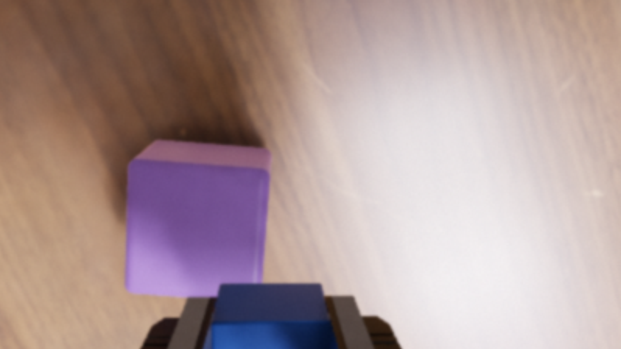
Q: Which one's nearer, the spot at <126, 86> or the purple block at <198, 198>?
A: The purple block at <198, 198>.
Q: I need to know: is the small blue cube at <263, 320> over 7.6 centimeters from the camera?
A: Yes.
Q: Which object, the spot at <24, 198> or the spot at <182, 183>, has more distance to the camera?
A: The spot at <24, 198>.
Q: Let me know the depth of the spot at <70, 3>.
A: About 22.3 centimeters.
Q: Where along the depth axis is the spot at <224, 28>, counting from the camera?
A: About 22.6 centimeters.
